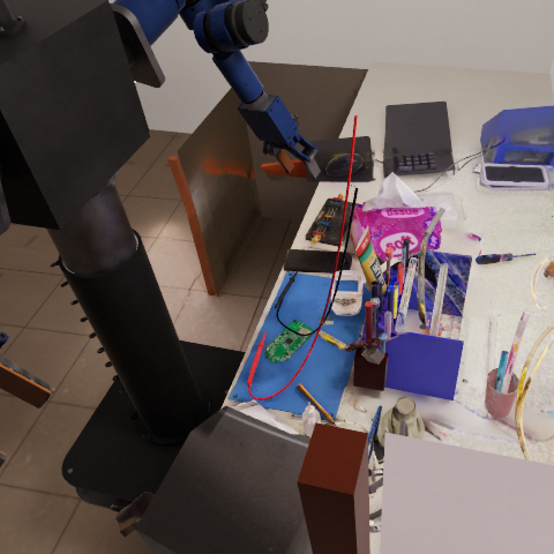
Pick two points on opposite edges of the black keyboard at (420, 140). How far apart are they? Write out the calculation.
Real span ≈ 19.7 cm
Edge pixels: (384, 143), (451, 138)
Apparent span = √((451 - 384)² + (143 - 138)²) = 67 px
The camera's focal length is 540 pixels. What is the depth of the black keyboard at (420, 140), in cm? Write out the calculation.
Distance from the camera = focal length · real span / apparent span = 540 · 19.7 / 67 = 158.8 cm
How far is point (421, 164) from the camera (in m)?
1.499
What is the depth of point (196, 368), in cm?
159.4
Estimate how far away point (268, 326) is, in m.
1.116
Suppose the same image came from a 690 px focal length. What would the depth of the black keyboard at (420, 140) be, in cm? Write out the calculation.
Distance from the camera = focal length · real span / apparent span = 690 · 19.7 / 67 = 202.9 cm
